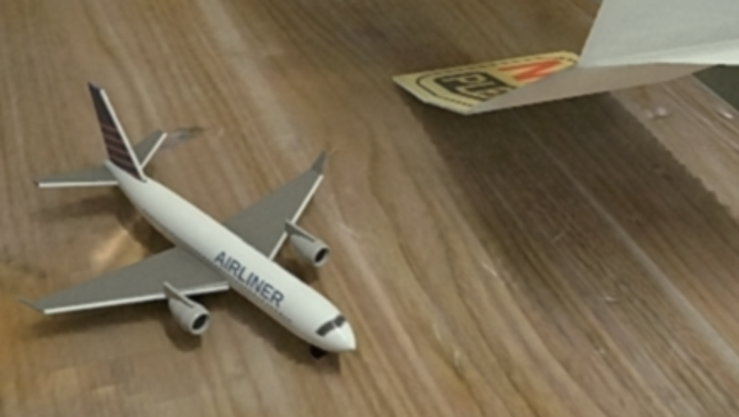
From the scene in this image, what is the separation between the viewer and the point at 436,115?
0.482 m

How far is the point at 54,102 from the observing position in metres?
0.484

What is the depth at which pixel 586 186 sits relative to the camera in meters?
0.435

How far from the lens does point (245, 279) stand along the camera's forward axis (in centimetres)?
34.7

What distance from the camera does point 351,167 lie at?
0.443 meters

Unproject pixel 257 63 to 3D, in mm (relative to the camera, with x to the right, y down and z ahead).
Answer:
(-56, -74, 522)

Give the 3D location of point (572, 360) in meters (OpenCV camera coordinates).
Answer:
(0.070, 0.052, 0.345)

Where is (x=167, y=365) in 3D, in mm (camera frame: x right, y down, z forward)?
(-67, 52, 340)

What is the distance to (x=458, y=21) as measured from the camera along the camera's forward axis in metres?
0.571

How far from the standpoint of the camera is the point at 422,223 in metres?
0.410

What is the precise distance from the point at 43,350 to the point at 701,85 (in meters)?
0.345

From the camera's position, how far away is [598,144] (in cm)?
46.4

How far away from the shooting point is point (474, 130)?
0.472m

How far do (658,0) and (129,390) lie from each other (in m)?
0.211
